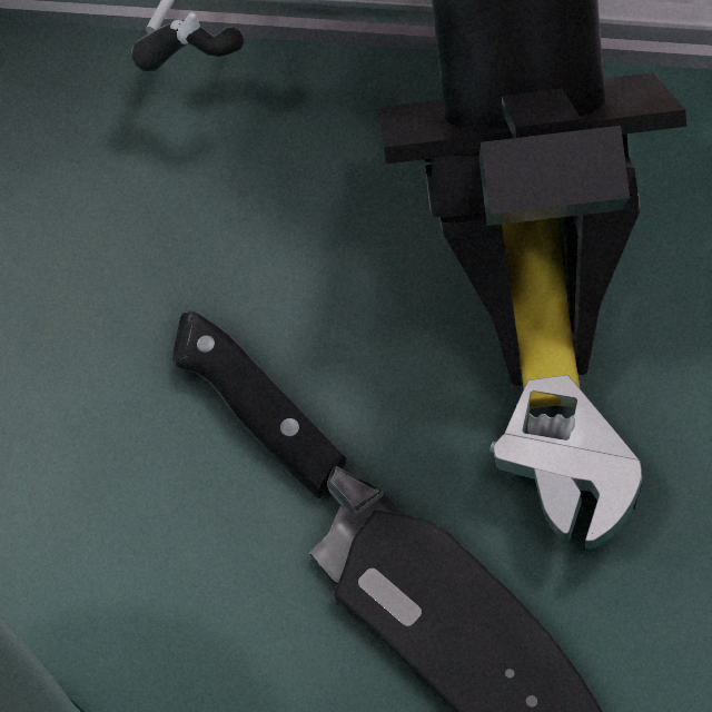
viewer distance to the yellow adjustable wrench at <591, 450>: 61.3 cm
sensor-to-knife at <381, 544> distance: 63.2 cm
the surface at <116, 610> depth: 64.1 cm
